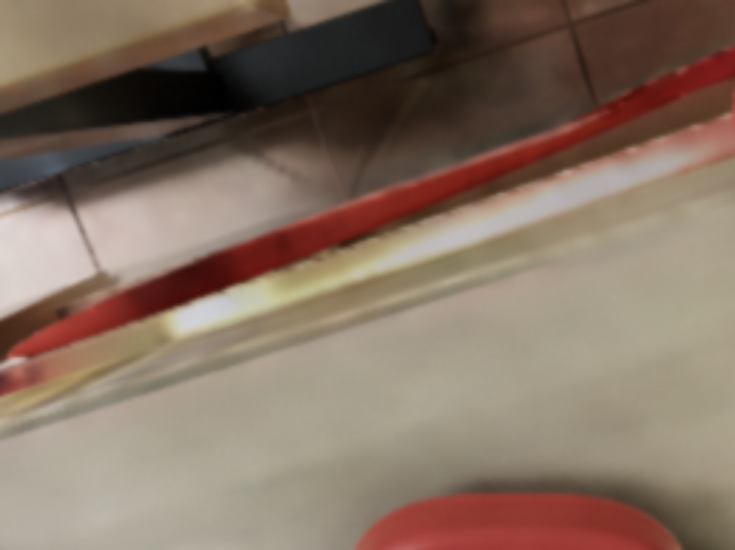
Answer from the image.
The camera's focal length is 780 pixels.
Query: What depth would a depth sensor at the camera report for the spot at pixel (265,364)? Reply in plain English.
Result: Maybe 157mm.
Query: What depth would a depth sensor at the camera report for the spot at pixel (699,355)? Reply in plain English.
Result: Maybe 143mm.
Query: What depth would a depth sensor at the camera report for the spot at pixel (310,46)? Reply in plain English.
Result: Maybe 953mm.
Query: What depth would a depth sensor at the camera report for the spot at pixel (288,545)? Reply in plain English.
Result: Maybe 166mm.
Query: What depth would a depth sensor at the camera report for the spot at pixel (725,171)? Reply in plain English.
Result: Maybe 151mm.
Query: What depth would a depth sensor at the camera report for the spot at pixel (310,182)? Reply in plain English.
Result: Maybe 1071mm.
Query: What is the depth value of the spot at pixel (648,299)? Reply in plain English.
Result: 142mm from the camera.
